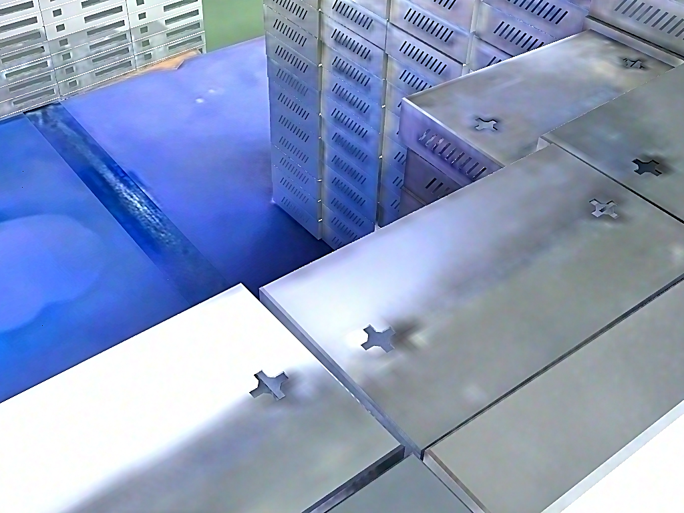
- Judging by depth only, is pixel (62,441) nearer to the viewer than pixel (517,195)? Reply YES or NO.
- YES
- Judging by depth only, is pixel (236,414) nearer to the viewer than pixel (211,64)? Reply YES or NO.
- YES
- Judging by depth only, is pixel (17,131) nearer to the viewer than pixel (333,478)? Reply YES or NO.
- NO
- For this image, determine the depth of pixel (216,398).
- 26.6 cm, roughly.
